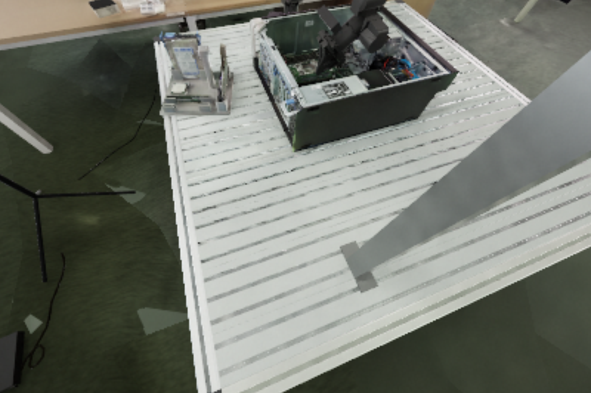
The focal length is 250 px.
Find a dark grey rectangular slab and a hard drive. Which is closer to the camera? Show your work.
Dark grey rectangular slab: at (5, 358), depth ≈ 105.3 cm
Hard drive: at (188, 50), depth ≈ 77.5 cm
Compare the depths: 77.5 < 105.3
Closer: hard drive
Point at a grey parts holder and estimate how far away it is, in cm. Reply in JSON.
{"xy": [198, 84], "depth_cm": 84.9}
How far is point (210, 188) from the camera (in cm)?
64.0
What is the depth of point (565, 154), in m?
0.148
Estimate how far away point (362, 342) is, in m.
0.478
